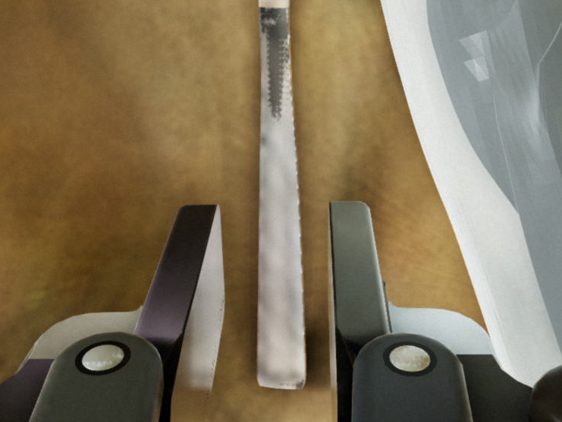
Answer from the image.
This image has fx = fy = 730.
- the silver spoon located at <281, 146> camera depth (m): 0.15
- lens-to-point <246, 72> distance (m): 0.16
- lens-to-point <210, 323> distance (m): 0.11
- far object point <102, 367> vs point <284, 262>: point <284, 262>
- Euclidean point <246, 72>–point <374, 33> (m): 0.03
